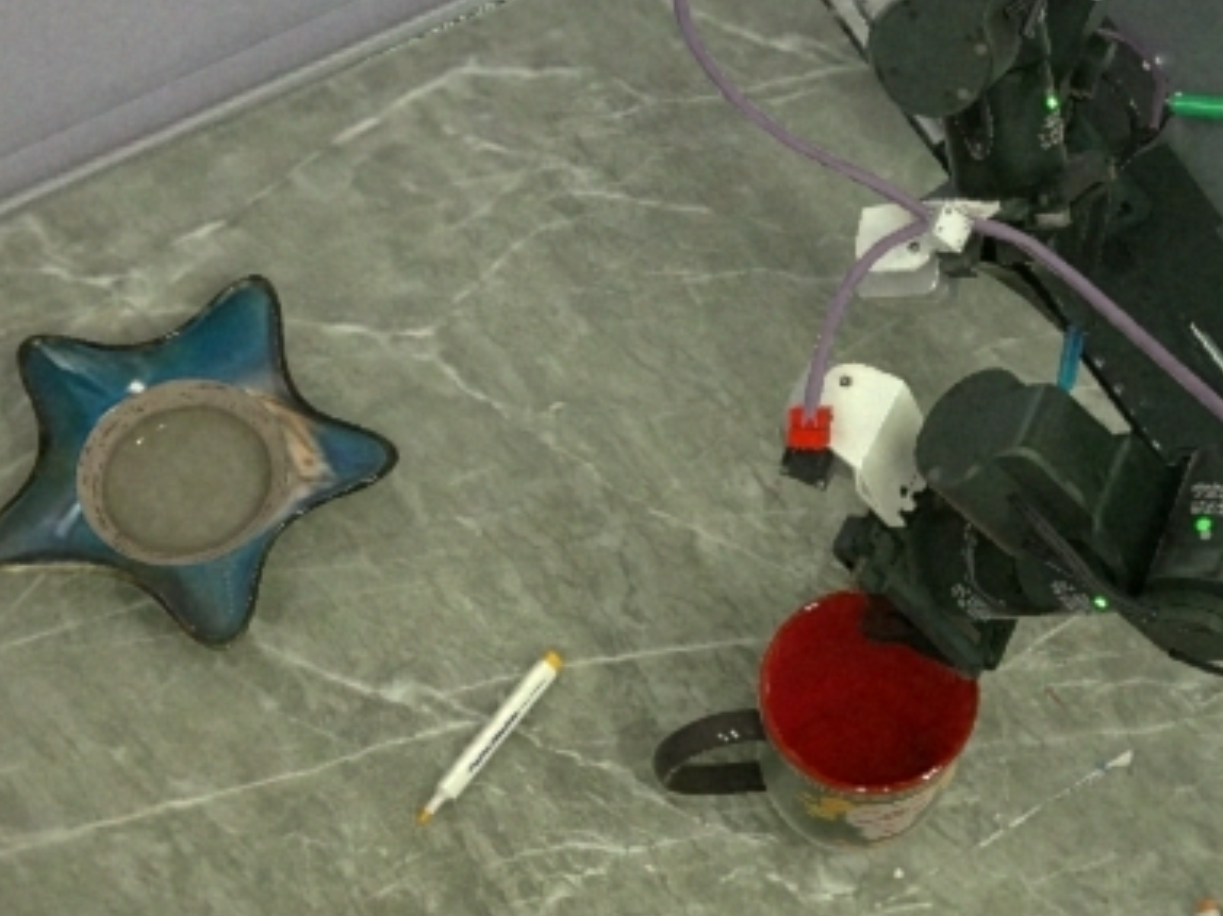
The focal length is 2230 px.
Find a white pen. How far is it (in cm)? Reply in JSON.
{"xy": [477, 754], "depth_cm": 117.2}
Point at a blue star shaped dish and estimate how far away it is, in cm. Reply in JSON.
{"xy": [228, 419], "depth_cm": 123.9}
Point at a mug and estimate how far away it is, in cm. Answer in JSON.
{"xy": [847, 697], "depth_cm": 118.7}
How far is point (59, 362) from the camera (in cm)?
121.7
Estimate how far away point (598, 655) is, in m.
1.21
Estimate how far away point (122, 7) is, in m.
1.31
